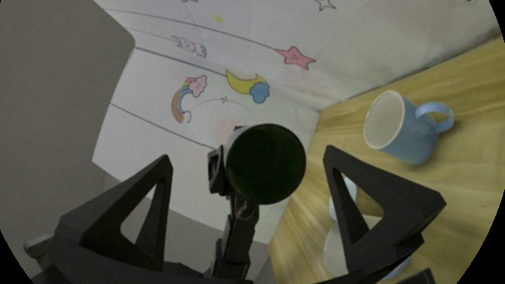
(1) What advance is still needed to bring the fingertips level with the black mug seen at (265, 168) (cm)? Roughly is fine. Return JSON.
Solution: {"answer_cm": 10}
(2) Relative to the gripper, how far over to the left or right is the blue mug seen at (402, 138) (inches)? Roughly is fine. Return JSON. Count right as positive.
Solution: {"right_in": 7}
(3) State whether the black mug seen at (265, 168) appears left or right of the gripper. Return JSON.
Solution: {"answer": "right"}
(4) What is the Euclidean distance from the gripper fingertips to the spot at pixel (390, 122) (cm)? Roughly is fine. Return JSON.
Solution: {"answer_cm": 25}
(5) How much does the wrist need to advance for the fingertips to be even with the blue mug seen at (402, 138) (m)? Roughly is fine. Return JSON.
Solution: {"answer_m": 0.03}
